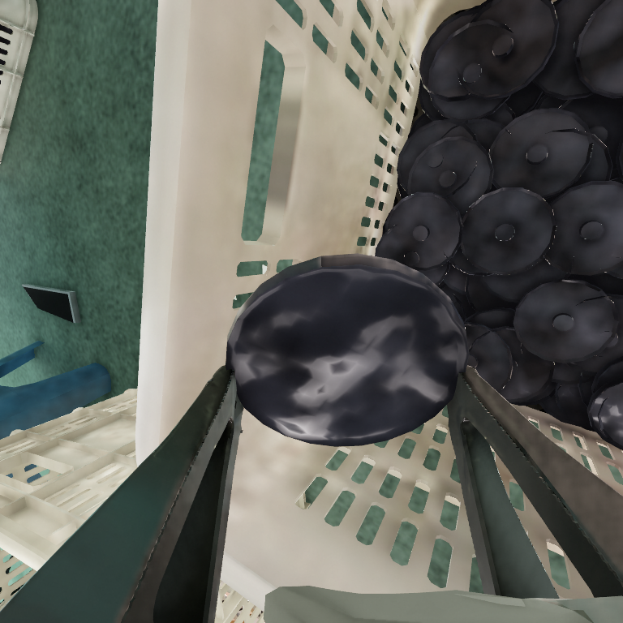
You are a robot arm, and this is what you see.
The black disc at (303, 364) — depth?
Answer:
10.1 cm
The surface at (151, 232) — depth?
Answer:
13.7 cm
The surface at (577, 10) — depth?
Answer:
24.4 cm
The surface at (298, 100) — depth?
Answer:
17.7 cm
